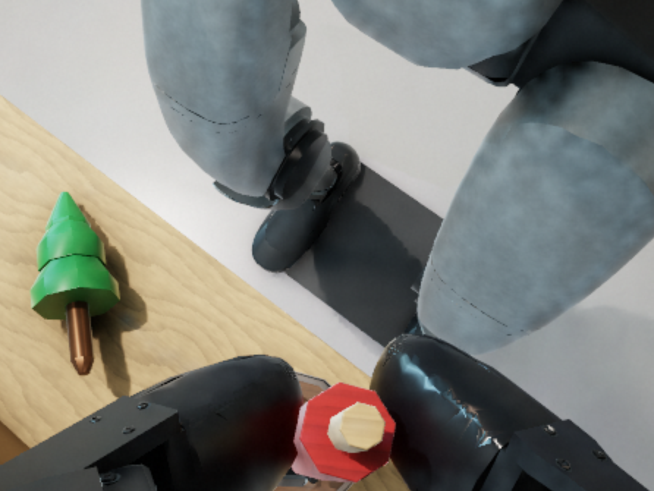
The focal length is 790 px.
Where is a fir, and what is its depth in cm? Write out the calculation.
Pixel: (72, 242)
Edge pixels: (38, 269), (118, 301)
Size in the image = √((118 - 38)² + (301 - 269)²) = 86 px
Real size ≈ 3.0 cm
Distance from the camera = focal length × real size / size in the image = 790 × 3.0 / 86 = 27.6 cm
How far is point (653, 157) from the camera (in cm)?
34.5
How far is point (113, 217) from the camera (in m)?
0.29
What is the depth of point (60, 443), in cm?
11.0
